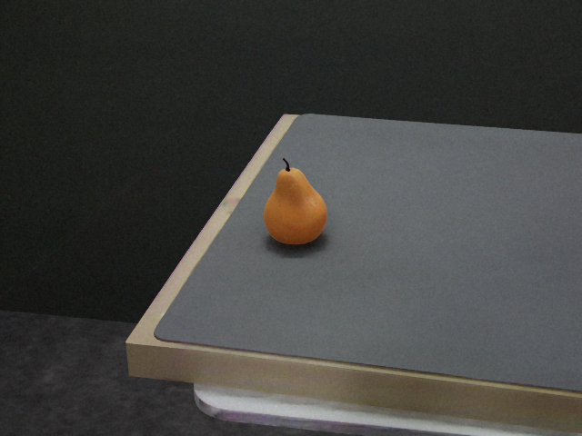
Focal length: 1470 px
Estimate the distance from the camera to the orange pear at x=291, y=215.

5.4 feet

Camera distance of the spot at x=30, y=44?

9.3 feet

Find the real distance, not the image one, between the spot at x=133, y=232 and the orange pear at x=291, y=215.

4.5 feet

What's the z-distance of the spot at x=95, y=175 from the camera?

9.6 feet

